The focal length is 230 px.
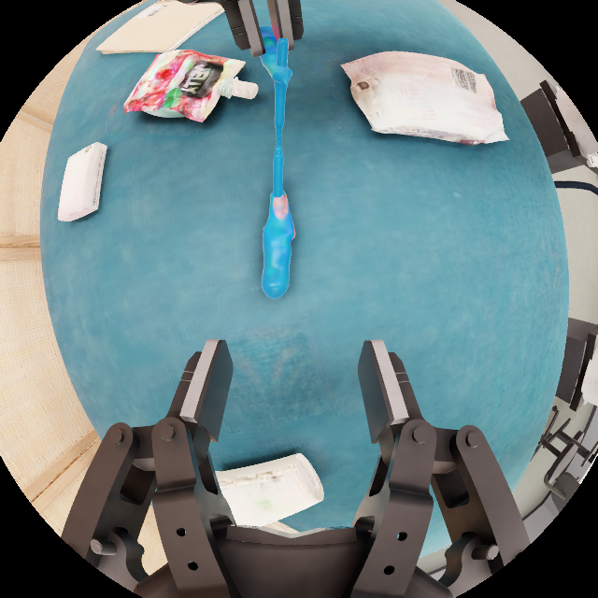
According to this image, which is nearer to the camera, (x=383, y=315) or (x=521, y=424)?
(x=383, y=315)

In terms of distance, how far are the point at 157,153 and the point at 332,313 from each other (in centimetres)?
20.9

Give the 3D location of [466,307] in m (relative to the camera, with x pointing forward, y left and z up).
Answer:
(0.172, -0.151, -0.008)

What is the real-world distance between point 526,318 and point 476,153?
7.40 inches

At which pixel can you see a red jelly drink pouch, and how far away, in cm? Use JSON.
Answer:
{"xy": [161, 95], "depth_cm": 12.1}

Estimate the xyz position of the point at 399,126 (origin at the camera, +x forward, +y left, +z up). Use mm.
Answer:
(136, -79, 136)

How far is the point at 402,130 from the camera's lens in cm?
14.1

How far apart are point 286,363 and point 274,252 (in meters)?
0.086

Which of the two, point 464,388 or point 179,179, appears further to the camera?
point 464,388

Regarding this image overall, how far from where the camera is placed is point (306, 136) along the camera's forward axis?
15.4 centimetres

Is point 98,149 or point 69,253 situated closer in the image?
point 98,149

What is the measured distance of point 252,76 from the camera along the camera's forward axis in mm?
143

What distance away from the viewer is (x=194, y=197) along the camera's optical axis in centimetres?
16.0

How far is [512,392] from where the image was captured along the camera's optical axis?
0.612 feet

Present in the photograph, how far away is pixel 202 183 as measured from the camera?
158 mm

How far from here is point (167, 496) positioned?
3.5 cm

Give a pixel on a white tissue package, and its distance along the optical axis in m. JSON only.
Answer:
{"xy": [390, 106], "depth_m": 0.131}

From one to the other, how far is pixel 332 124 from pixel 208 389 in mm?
200

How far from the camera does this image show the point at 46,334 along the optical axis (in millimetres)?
296
